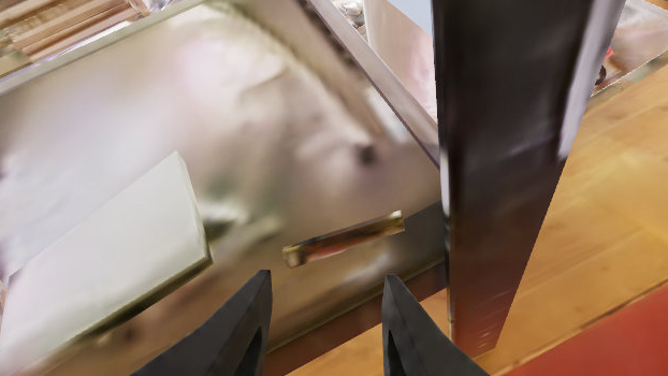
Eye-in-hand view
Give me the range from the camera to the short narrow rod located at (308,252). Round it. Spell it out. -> Six inches
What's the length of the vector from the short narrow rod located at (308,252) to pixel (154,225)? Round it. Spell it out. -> Three inches
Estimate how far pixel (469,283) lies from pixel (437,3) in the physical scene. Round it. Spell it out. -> Five inches
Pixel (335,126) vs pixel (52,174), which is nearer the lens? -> Pixel (335,126)
